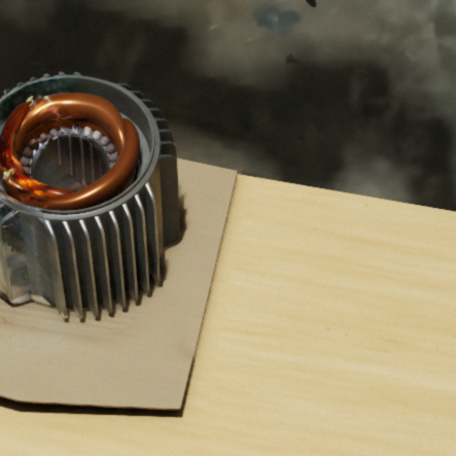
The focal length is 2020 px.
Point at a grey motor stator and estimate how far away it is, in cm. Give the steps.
Position in the image: (81, 181)
Endpoints: (62, 72), (77, 314)
Span in the image = √((77 − 62)² + (314 − 72)²) = 242 px
Real span ≈ 18.9 cm
Depth = focal length × real span / span in the image = 2020 × 18.9 / 242 = 157.8 cm
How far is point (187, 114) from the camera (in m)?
2.67
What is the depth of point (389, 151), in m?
2.63
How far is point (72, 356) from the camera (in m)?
1.57
